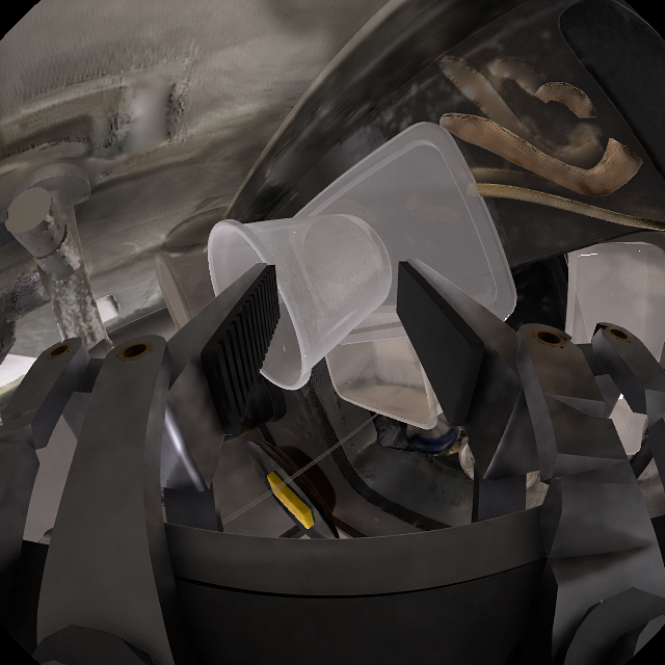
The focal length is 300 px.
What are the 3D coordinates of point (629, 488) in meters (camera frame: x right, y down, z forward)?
(0.025, 0.013, 0.014)

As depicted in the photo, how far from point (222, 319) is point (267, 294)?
0.032m

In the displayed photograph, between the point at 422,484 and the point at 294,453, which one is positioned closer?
the point at 422,484

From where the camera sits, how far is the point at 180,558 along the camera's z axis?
1.8cm

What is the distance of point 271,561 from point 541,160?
0.155 m

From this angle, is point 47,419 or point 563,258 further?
point 563,258

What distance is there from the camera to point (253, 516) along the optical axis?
616 mm

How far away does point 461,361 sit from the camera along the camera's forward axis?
5.3 cm

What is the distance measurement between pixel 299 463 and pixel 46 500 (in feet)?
1.868

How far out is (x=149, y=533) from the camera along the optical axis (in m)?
0.016

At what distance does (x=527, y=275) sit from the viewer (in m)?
0.222

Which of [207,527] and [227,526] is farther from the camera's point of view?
[227,526]

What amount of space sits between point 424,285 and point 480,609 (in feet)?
0.245

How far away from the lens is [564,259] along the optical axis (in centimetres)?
17.6

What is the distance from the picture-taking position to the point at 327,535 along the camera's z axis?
47.1cm

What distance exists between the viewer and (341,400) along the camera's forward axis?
1.462 feet

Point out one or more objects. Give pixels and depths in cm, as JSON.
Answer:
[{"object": "light brown curved strips", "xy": [483, 134], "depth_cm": 10.8}]

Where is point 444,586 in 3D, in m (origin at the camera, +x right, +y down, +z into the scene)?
(0.008, 0.019, 0.016)
